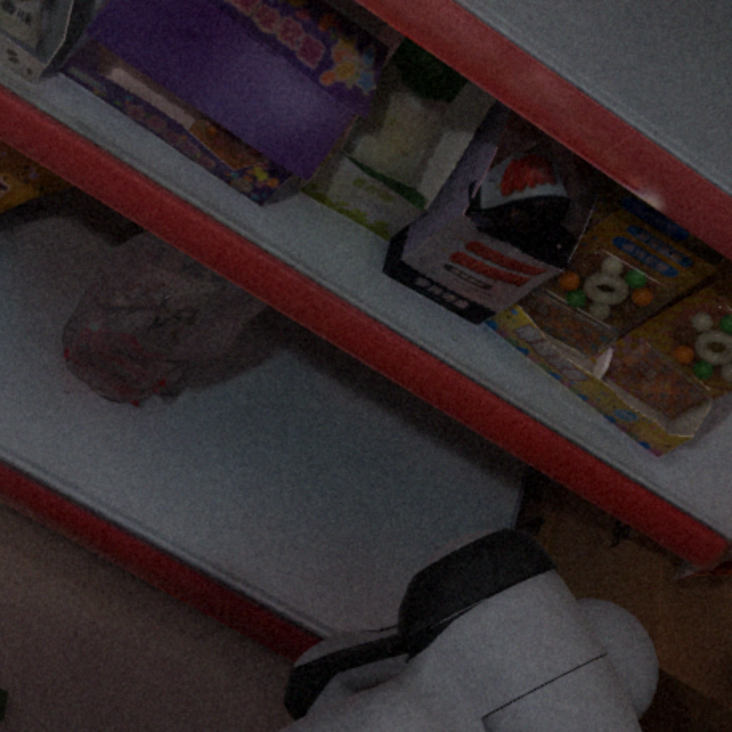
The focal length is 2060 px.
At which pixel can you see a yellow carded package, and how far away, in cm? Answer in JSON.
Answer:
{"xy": [723, 342], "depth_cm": 173.5}

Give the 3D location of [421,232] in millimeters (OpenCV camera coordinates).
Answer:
(46, -110, 1692)

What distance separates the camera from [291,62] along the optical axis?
1573 mm

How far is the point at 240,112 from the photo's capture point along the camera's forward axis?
159.6cm

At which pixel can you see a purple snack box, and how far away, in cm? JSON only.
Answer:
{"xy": [255, 27], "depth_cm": 156.3}

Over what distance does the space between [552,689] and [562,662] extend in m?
0.018

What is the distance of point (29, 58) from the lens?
156.9 cm

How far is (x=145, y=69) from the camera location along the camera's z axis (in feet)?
5.172

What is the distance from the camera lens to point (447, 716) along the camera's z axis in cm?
129.4

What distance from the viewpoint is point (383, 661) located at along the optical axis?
1593 mm

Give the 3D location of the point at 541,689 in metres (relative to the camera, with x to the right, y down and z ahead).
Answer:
(0.109, 0.200, 1.290)

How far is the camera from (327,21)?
5.232 feet

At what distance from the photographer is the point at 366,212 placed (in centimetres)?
171.2
